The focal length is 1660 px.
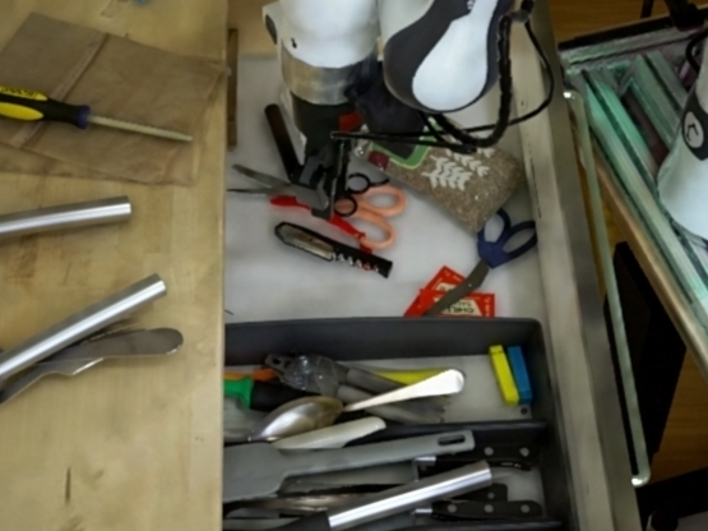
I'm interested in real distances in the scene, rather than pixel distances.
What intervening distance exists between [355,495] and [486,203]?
0.36m

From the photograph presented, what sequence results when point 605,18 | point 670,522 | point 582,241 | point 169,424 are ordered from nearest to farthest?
point 670,522 → point 169,424 → point 582,241 → point 605,18

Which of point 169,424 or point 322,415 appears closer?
point 169,424

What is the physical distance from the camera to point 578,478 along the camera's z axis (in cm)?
152.0

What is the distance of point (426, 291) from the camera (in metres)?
1.68

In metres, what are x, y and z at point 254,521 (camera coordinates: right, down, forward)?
(-0.089, 0.229, 1.496)

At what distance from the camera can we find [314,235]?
1709mm

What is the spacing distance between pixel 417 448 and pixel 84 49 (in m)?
0.50

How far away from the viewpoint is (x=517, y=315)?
1668mm

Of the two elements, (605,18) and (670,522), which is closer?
(670,522)

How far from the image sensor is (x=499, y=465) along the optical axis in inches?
60.29

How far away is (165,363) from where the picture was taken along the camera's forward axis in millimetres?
1394

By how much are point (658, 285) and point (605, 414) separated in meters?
0.29

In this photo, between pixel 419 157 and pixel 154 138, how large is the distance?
0.32 m

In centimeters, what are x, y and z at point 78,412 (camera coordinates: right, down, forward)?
(-22.3, 11.9, 136.3)

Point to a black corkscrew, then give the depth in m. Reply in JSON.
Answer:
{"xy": [331, 248], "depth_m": 1.698}

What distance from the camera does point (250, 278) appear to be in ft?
5.55

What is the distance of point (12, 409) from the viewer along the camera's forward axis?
136.4 cm
